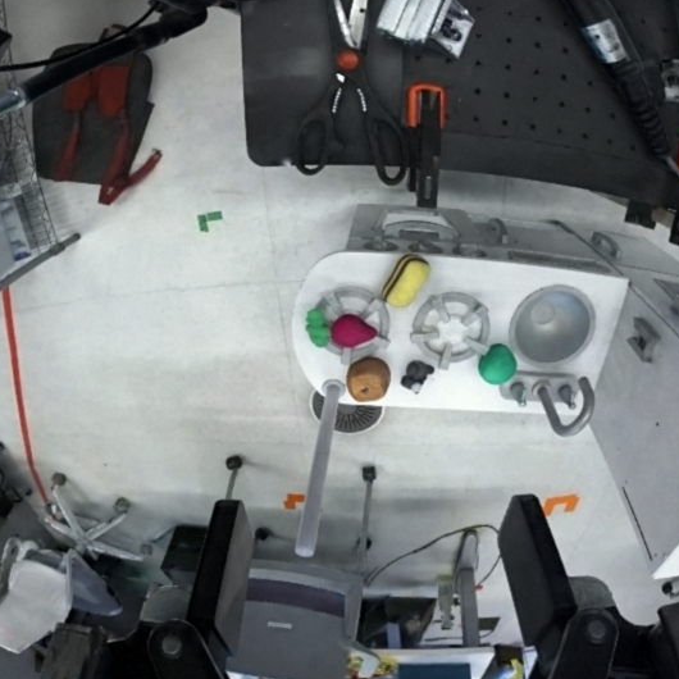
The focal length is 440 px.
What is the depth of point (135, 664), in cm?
7.2
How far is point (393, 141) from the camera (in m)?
0.34
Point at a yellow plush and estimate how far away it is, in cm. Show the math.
Location: (411, 269)
Opposite edges: (391, 304), (420, 256)
Size in the image = √((420 - 391)² + (304 - 256)²) = 56 px
Real size ≈ 8.6 cm
Depth = focal length × real size / size in the image = 440 × 8.6 / 56 = 67.6 cm
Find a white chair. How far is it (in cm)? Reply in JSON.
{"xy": [67, 589], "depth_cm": 147.0}
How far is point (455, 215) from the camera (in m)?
0.90
